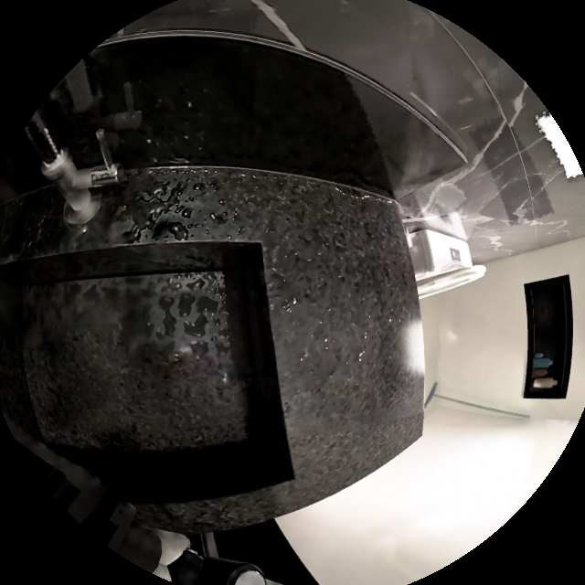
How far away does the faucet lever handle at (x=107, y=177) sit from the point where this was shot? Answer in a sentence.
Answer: The depth at the faucet lever handle at (x=107, y=177) is 11.4 centimetres.
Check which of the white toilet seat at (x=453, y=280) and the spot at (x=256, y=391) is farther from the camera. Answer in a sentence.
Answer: From the camera's viewpoint, the farther of the white toilet seat at (x=453, y=280) and the spot at (x=256, y=391) is the white toilet seat at (x=453, y=280).
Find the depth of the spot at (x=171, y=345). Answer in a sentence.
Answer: The z-distance from the camera to the spot at (x=171, y=345) is 25.4 centimetres.
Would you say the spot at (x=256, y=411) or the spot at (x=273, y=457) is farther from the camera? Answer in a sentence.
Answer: As for the spot at (x=256, y=411) and the spot at (x=273, y=457), the farther away is the spot at (x=256, y=411).
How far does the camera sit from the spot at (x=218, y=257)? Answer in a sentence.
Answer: The spot at (x=218, y=257) has a depth from the camera of 24.2 centimetres.
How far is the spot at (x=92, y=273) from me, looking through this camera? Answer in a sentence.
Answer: In this image, the depth of the spot at (x=92, y=273) is roughly 20.1 centimetres.
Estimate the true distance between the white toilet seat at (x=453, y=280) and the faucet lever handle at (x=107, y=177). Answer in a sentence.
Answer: The vector from the white toilet seat at (x=453, y=280) to the faucet lever handle at (x=107, y=177) has a length of 68.2 centimetres.
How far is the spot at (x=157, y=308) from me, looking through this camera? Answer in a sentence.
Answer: From the viewpoint of this photo, the spot at (x=157, y=308) is 25.4 centimetres away.
